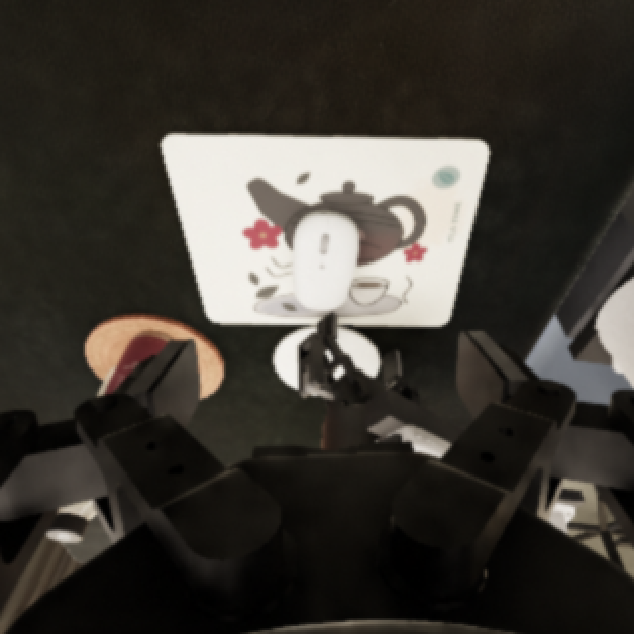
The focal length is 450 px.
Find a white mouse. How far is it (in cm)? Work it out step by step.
Pixel: (324, 279)
Opposite edges: (293, 260), (357, 260)
Size in the image = 357 - 293 = 64 px
True size ~ 5.7 cm
Depth = focal length * true size / size in the image = 450 * 5.7 / 64 = 40.1 cm
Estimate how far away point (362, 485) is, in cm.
7.6
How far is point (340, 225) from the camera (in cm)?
38.9
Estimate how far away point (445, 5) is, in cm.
29.6
